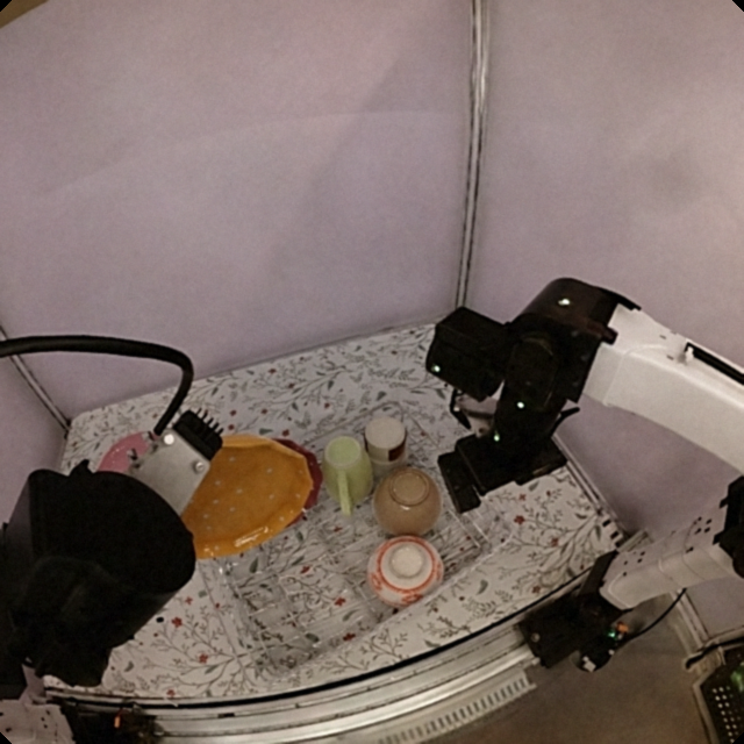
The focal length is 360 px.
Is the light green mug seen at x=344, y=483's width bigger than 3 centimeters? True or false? True.
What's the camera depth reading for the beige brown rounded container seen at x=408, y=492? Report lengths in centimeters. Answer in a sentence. The beige brown rounded container seen at x=408, y=492 lies at roughly 50.8 centimeters from the camera.
